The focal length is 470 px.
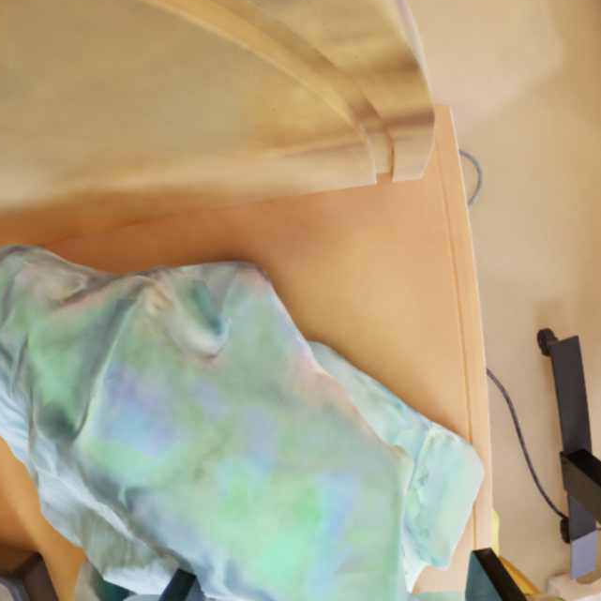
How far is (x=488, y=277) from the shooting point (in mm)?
979

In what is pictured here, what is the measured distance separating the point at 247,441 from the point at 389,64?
0.104m

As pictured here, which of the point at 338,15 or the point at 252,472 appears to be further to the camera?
the point at 252,472

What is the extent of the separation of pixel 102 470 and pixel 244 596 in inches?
2.10

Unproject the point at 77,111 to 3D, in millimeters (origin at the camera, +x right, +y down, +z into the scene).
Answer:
(-46, -39, 84)

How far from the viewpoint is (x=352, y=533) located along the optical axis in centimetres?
12.3

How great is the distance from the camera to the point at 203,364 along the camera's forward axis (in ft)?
0.494

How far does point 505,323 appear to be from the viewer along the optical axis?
98.1cm

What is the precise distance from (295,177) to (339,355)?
0.301 ft

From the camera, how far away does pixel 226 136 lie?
12.2cm

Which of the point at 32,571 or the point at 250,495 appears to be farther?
the point at 32,571

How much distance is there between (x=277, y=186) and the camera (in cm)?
20.3

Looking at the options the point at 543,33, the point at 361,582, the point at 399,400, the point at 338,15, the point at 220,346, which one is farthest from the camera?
the point at 543,33

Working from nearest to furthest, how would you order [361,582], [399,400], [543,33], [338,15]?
[338,15] → [361,582] → [399,400] → [543,33]

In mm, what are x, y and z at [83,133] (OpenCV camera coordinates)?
(-50, -39, 97)

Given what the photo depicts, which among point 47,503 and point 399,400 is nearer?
point 47,503

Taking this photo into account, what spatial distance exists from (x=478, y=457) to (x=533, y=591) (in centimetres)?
38.2

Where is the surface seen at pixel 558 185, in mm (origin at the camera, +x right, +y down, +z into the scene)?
(590, -273, 953)

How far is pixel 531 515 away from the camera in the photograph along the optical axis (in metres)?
1.000

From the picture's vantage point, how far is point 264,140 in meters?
0.132

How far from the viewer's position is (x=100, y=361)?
0.420 feet

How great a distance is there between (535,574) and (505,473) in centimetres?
35.2

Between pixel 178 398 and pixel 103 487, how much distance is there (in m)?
0.034
